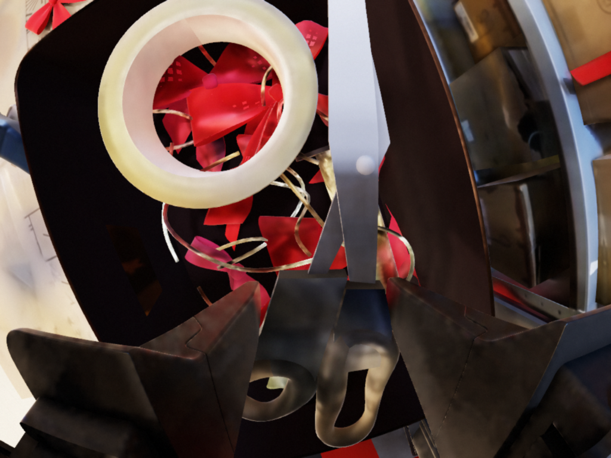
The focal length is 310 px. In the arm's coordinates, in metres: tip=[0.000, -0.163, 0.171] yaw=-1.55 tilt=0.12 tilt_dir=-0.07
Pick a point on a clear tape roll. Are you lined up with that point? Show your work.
Clear tape roll: pixel (193, 25)
Spot straight below the gripper: (307, 242)
Error right in the picture ≈ -0.056 m
Error up in the picture ≈ 0.119 m
Picture right, in the arm's axes = (cos(yaw), sin(yaw)) = (cos(-1.55), sin(-1.55)) = (0.021, -1.000)
Picture up, in the arm's axes = (-sin(yaw), cos(yaw)) = (1.000, 0.021)
Move = error right × picture right + error up × picture up = -0.056 × (0.021, -1.000) + 0.119 × (1.000, 0.021) = (0.118, 0.058) m
Target = tip + move = (0.000, -0.163) + (0.118, 0.058) = (0.118, -0.105) m
Distance to move = √(0.118² + 0.058²) = 0.131 m
Lined up (within 0.02 m)? 0.131 ≥ 0.02, so no
